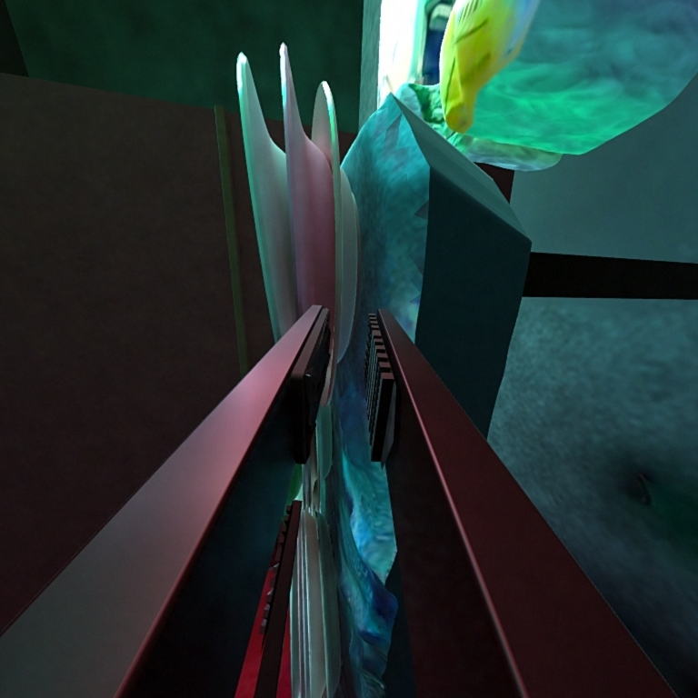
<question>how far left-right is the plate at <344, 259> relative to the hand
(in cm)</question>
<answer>Left by 0.3 cm</answer>
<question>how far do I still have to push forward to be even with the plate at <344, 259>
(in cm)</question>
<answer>5.4 cm</answer>
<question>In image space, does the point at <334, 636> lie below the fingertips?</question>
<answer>Yes</answer>
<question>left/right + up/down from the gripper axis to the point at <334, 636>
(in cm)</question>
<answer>Left by 1.7 cm; down by 37.9 cm</answer>
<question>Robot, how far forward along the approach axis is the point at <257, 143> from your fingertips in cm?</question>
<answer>2.3 cm</answer>
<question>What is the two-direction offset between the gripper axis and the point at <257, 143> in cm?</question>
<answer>Left by 3.1 cm; up by 6.1 cm</answer>
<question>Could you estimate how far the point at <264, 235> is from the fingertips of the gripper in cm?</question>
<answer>4.3 cm</answer>
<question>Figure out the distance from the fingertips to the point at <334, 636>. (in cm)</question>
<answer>38.0 cm</answer>
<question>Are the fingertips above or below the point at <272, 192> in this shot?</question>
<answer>Below</answer>
